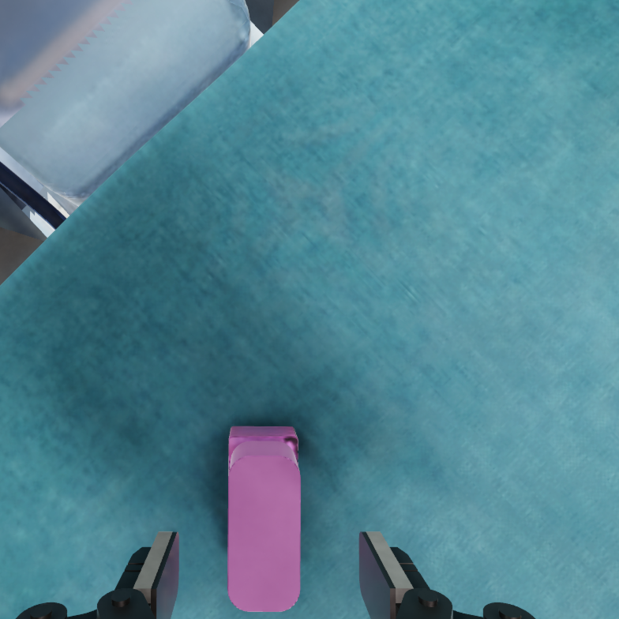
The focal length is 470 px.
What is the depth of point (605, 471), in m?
0.222
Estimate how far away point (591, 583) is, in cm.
22.0
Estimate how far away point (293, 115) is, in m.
0.226
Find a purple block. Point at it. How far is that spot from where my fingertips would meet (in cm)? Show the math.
Where the fingertips would meet: pixel (269, 559), depth ~ 16.7 cm
Purple block: pixel (249, 476), depth ~ 18.3 cm
Ahead = object depth - fingertip depth = 18.3 - 16.7 = 1.6 cm
Right of the fingertips ~ -0.7 cm
Down from the fingertips ~ -2.3 cm
Straight-line distance = sqrt(ahead**2 + right**2 + down**2) = sqrt(1.6**2 + (-0.7)**2 + (-2.3)**2) = 2.9 cm
